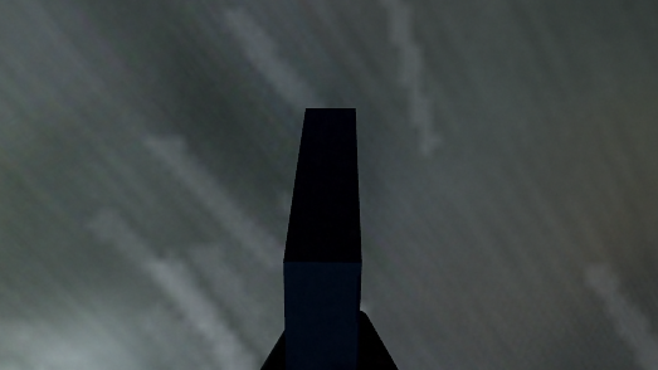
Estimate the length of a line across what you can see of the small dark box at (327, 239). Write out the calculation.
Real size ≈ 1.1 cm
Edges: (286, 239), (361, 239)
Size in the image = 361 - 286 = 75 px
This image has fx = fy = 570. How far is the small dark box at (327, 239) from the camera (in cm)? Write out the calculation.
Distance = focal length × real size / size in the image = 570 × 1.1 / 75 = 8.4 cm
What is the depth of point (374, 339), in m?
0.093
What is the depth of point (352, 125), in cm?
11.5
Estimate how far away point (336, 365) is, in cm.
8.3
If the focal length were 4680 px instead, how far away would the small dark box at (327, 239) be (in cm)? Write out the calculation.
Distance = focal length × real size / size in the image = 4680 × 1.1 / 75 = 68.6 cm
